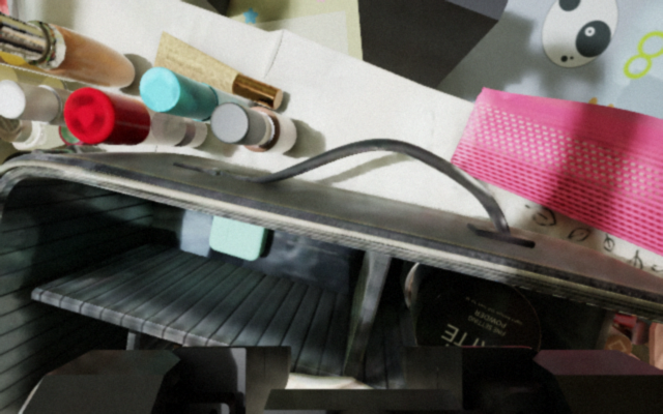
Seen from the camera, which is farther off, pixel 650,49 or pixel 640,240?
pixel 650,49
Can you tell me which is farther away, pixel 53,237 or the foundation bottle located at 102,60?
the foundation bottle located at 102,60
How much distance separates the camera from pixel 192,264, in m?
0.331 meters
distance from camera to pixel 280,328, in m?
0.257 meters
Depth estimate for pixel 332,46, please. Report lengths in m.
0.698 meters
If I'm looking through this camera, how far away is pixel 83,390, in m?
0.090 meters
